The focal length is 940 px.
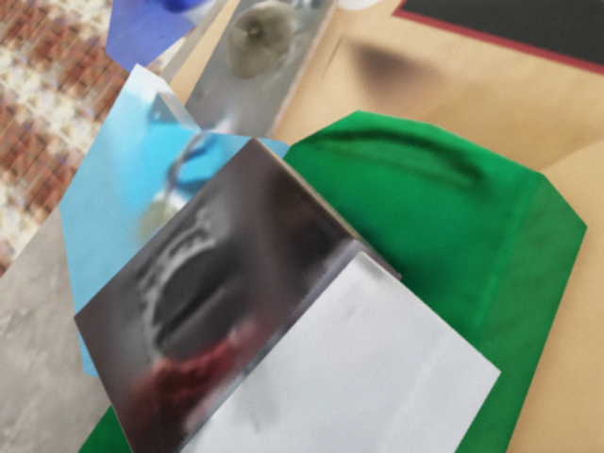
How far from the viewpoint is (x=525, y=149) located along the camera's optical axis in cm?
36.6

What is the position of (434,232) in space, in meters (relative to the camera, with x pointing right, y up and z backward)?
(0.045, -0.002, -0.316)

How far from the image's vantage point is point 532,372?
313 mm

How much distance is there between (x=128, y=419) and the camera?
319 millimetres

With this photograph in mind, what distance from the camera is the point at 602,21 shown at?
374mm

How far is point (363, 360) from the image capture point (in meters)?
0.268

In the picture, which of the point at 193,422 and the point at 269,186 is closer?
the point at 193,422

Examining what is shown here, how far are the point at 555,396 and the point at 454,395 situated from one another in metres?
0.060

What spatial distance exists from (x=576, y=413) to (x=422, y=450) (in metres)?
0.066

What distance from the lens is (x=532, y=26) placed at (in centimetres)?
39.7

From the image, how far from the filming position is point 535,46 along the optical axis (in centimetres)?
39.0

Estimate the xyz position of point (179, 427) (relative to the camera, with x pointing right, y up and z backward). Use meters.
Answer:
(-0.039, -0.064, -0.302)

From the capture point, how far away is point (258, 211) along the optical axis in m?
0.330

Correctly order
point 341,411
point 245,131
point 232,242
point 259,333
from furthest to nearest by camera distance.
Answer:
point 245,131, point 232,242, point 259,333, point 341,411

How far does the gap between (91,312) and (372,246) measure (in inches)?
4.49

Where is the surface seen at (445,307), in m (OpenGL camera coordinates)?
(0.046, -0.026, -0.298)

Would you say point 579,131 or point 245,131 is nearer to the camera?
point 579,131

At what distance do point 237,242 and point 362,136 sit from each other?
70mm

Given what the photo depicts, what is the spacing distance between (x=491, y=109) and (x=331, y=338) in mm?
152

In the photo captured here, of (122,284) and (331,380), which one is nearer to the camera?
(331,380)

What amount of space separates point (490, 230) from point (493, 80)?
0.375 feet

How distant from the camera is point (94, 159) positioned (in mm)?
511

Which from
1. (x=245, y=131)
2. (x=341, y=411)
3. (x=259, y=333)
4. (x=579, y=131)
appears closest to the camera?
(x=341, y=411)
